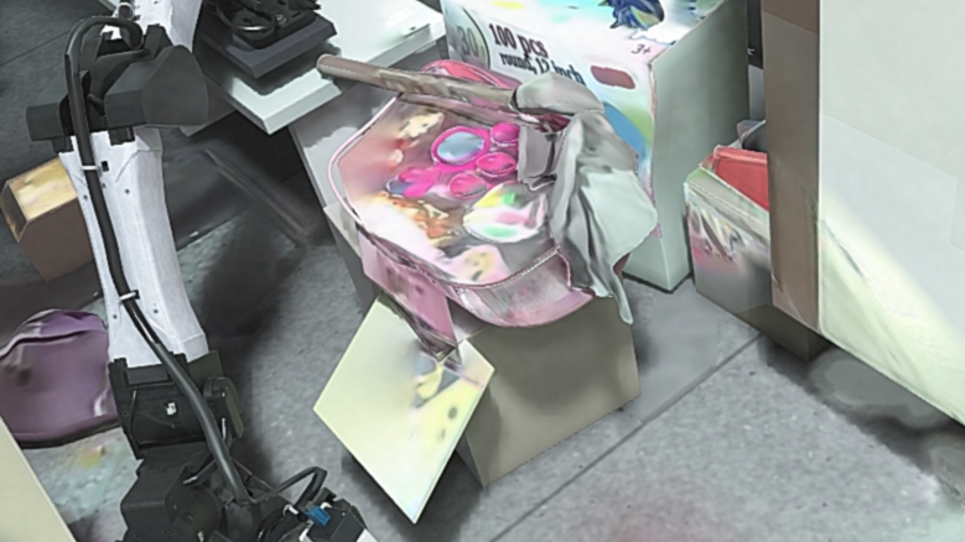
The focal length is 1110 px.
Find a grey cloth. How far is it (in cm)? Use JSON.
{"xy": [613, 206], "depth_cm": 88.9}
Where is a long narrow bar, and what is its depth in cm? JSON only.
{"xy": [472, 93], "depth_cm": 99.7}
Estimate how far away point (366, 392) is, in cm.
96.4
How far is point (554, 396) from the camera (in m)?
1.05
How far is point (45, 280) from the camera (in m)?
1.39
